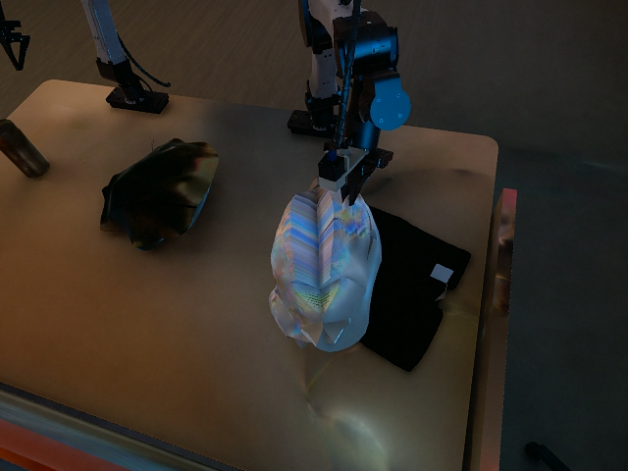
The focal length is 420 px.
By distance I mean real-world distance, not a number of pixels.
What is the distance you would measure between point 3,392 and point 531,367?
154.8cm

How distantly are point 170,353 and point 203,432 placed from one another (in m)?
0.178

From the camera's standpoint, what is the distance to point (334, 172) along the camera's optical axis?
59.1cm

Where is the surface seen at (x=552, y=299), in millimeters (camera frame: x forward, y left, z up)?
(1618, -924, -249)

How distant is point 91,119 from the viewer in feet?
4.366

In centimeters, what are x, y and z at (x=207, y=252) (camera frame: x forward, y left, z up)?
(100.4, 25.6, -4.1)

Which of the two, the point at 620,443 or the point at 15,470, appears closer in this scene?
the point at 15,470

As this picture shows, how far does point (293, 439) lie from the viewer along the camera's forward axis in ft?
2.493

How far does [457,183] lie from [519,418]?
0.889 metres

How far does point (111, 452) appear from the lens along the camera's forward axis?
72.8 centimetres

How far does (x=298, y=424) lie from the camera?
2.535ft

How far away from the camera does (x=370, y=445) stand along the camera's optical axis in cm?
74.1

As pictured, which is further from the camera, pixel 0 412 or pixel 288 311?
pixel 0 412

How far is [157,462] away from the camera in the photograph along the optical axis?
71.4 centimetres

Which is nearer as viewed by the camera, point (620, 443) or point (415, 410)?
point (415, 410)

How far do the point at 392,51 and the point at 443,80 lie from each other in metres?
1.993

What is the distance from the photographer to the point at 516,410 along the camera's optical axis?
1418 millimetres

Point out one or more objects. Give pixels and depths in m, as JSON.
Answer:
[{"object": "metallic flask", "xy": [34, 165], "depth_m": 1.178}]
